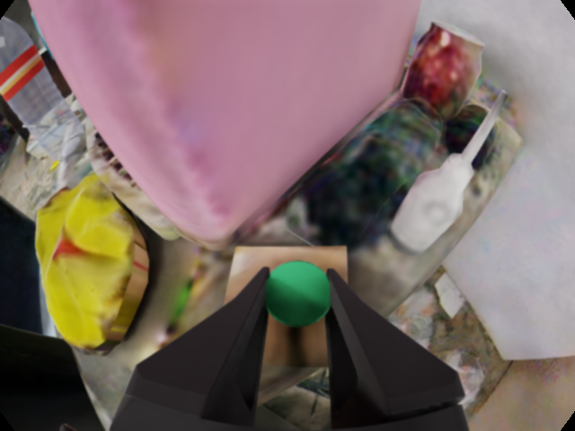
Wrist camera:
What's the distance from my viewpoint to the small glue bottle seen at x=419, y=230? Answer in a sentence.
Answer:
The camera is 4.7 inches from the small glue bottle seen at x=419, y=230.
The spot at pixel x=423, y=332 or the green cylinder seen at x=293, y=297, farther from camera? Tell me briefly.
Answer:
the spot at pixel x=423, y=332
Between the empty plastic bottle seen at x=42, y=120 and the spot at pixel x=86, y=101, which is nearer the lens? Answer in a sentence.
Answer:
The spot at pixel x=86, y=101 is closest.
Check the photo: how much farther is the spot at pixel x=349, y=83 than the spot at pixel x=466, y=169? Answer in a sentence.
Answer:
The spot at pixel x=349, y=83 is 2.3 inches farther back.
